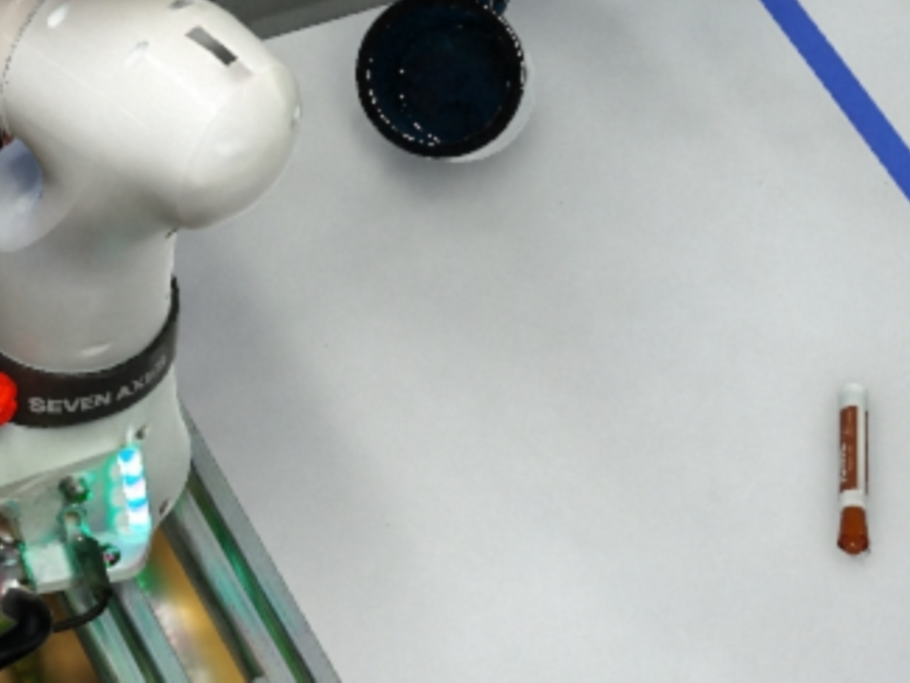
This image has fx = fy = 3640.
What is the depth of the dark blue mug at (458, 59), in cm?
225.1
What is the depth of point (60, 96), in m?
1.775
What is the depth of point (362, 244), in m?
2.273
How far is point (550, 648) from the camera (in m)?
2.074
